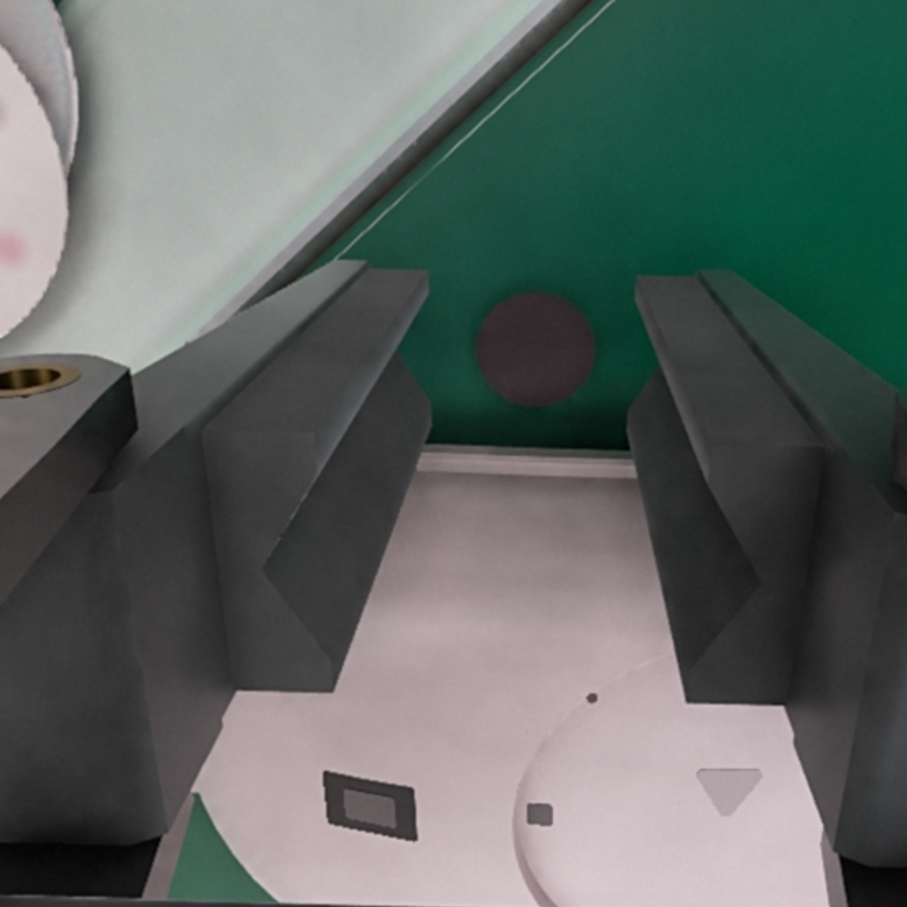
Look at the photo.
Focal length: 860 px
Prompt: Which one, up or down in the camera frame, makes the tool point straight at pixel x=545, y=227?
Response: Direction: up.

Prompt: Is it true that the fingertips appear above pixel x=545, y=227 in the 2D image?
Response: Nope.

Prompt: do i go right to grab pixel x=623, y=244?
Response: Yep.

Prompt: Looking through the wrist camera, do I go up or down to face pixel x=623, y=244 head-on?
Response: It has to go up to point at pixel x=623, y=244.

